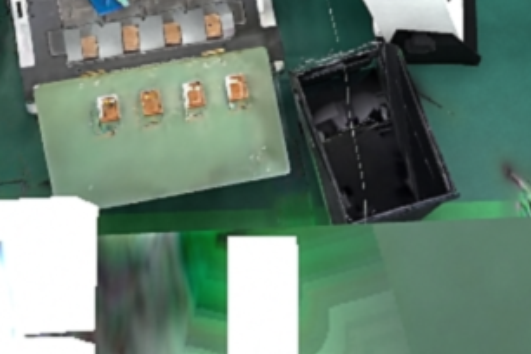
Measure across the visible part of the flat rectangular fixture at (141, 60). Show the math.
Physical size ≈ 28.2 cm
Edge pixels: (22, 83), (280, 34)
Apparent size = sqrt((280 - 22)^2 + (83 - 34)^2) = 263 px
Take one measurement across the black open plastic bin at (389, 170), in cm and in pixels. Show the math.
Physical size ≈ 13.3 cm
Edge pixels: (312, 157), (426, 119)
Apparent size = sqrt((426 - 312)^2 + (157 - 119)^2) = 120 px
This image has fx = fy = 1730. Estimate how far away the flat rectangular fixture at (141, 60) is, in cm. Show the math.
Distance from the camera = focal length * physical size / apparent size = 1730 * 28.2 / 263 = 185.5 cm
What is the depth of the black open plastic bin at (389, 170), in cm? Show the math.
Distance from the camera = focal length * physical size / apparent size = 1730 * 13.3 / 120 = 191.7 cm
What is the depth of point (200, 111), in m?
1.839
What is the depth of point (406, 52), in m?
1.974
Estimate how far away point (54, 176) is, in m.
1.805
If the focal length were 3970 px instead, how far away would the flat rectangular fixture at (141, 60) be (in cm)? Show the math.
Distance from the camera = focal length * physical size / apparent size = 3970 * 28.2 / 263 = 425.7 cm
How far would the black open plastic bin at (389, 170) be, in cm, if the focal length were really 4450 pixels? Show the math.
Distance from the camera = focal length * physical size / apparent size = 4450 * 13.3 / 120 = 493.2 cm
